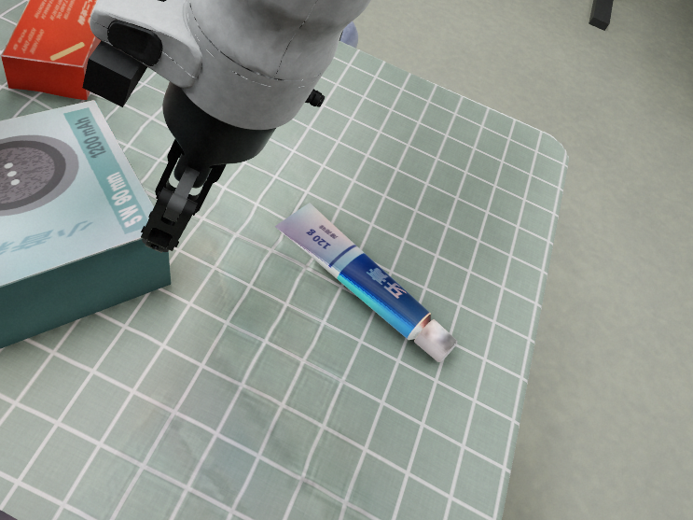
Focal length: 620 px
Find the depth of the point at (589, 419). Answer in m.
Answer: 1.49 m
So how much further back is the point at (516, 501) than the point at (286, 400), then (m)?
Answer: 0.78 m
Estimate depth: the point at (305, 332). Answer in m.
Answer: 0.60 m
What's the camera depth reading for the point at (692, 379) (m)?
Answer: 1.63 m
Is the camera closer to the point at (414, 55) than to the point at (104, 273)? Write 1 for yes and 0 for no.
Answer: 0
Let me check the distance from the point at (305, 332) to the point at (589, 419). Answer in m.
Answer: 1.12 m
